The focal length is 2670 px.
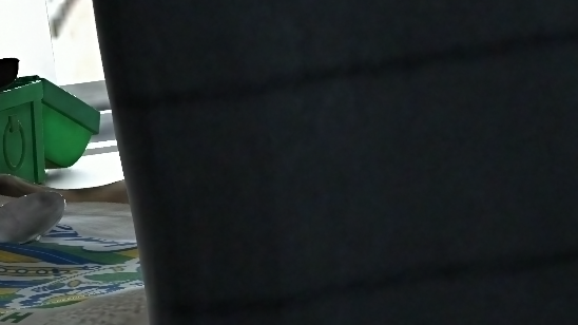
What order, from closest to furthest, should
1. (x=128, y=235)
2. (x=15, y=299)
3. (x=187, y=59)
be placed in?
1. (x=187, y=59)
2. (x=15, y=299)
3. (x=128, y=235)

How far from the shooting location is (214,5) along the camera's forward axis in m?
0.685

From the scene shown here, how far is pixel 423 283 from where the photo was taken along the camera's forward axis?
2.357 feet

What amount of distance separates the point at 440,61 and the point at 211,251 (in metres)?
0.079

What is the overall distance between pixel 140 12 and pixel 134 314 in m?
0.435

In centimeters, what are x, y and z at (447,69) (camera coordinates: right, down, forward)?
(4.2, -2.5, 71.2)

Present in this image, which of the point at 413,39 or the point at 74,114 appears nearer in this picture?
the point at 413,39

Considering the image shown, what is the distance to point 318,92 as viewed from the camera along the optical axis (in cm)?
70.3

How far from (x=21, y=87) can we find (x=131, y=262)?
358mm

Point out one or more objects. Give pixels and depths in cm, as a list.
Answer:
- metal spoon (25, 223): 130.0 cm

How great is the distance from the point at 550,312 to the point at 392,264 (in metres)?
0.045

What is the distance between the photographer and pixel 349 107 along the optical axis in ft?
2.320

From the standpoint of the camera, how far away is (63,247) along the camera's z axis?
4.158ft

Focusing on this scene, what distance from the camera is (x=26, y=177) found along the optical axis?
5.219ft

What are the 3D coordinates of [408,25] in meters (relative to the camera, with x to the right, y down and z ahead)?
(0.032, -0.036, 0.711)

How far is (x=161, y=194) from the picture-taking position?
70.7 centimetres

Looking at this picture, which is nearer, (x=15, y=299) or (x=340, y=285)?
(x=340, y=285)

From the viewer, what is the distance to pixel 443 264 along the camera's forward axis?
2.355 ft
